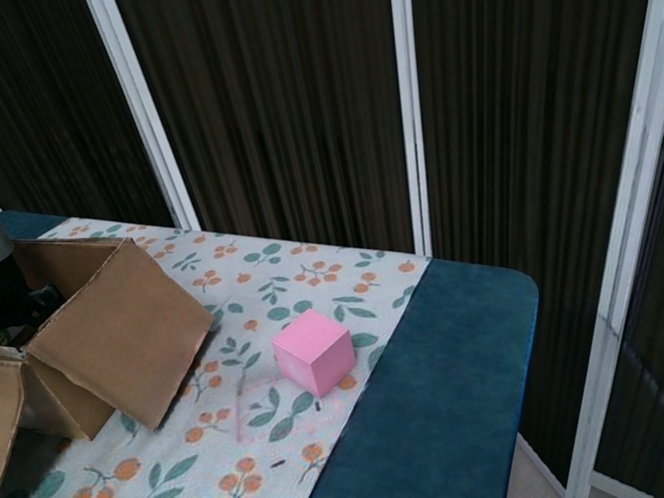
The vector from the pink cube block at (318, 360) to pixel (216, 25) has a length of 92.8 centimeters.
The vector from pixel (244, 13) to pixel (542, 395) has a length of 112.2 centimeters.
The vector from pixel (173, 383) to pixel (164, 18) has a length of 92.4 centimeters.
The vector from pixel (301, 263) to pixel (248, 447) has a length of 34.7 centimeters.
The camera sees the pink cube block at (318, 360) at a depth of 53.1 centimeters.
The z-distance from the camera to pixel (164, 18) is 112.4 centimeters.
